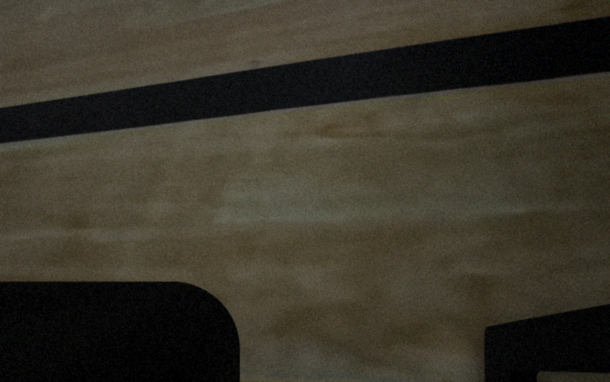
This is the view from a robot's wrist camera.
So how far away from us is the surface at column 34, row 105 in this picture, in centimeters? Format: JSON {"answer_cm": 31.0}
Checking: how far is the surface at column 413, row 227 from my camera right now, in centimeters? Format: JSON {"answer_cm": 16.1}
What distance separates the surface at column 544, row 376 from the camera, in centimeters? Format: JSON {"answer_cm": 12.0}
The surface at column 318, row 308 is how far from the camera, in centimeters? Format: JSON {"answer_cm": 15.1}
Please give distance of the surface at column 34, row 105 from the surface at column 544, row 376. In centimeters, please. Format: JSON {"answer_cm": 32.7}
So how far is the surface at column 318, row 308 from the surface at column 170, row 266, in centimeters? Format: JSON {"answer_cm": 6.5}
